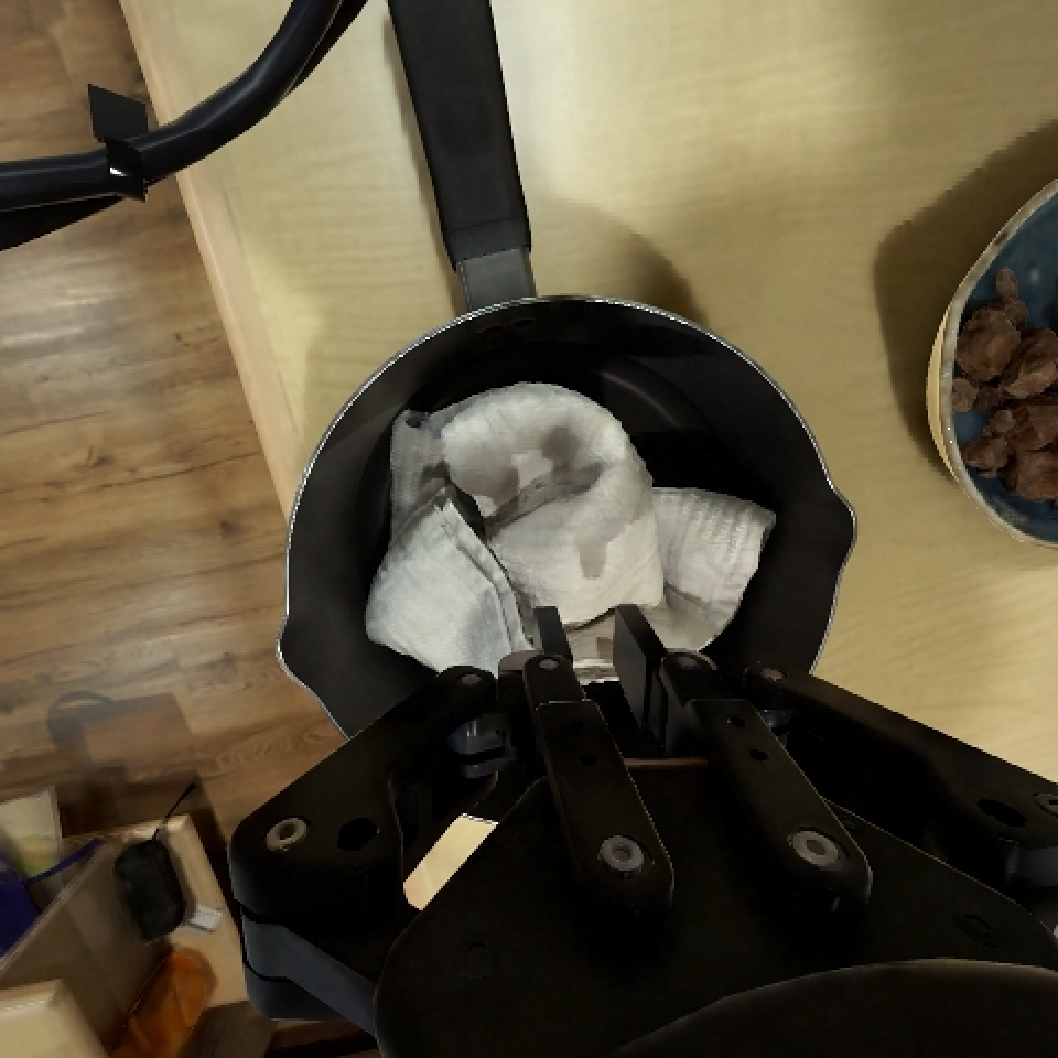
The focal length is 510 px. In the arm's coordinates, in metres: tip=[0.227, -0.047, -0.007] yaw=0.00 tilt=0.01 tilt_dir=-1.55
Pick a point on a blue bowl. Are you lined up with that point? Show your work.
Blue bowl: at (1045, 252)
Spot straight below the gripper: (570, 595)
Offset right in the image ≈ 0.234 m
Offset up in the image ≈ 0.148 m
Image right, in the arm's axes = (cos(yaw), sin(yaw)) = (cos(0.00), sin(0.00)) = (1.000, 0.000)
Image up, in the arm's axes = (-sin(yaw), cos(yaw)) = (0.000, 1.000)
Move = offset right * image right + offset up * image up = 0.234 * (1.000, 0.000) + 0.148 * (0.000, 1.000) = (0.234, 0.148) m
New position = tip + move = (0.227, -0.047) + (0.234, 0.148) = (0.461, 0.101) m
Distance to move = sqrt(0.234^2 + 0.148^2) = 0.277 m
Lined up (within 0.02 m)? 0.277 >= 0.02, so no
